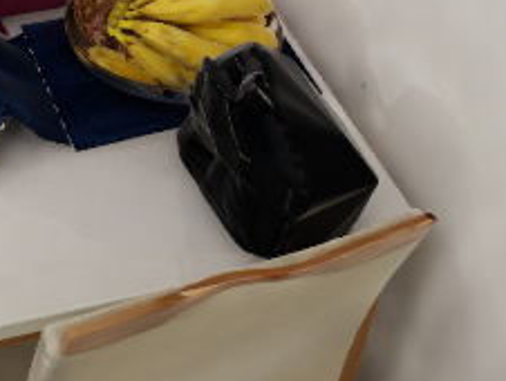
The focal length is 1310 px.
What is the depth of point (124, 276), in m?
1.515
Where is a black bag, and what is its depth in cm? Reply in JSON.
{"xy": [254, 155], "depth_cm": 148.9}
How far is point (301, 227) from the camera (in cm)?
152.0
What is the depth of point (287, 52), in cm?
186.2
